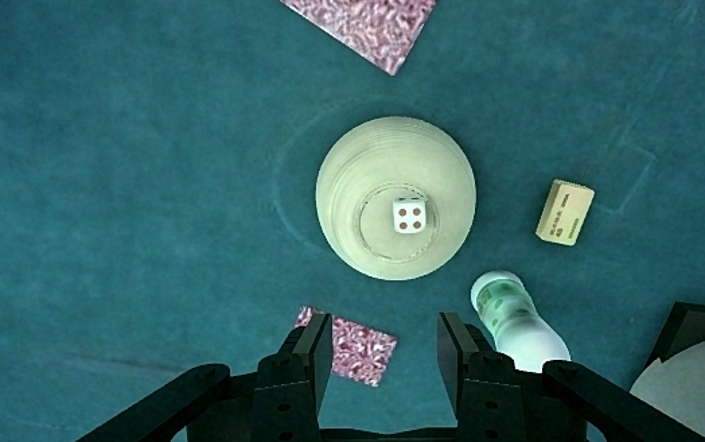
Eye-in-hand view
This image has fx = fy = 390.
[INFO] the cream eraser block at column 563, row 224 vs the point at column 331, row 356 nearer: The point at column 331, row 356
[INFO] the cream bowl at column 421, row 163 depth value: 22 cm
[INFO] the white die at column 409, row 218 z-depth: 21 cm
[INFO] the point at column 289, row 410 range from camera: 8 cm
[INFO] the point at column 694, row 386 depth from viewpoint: 26 cm
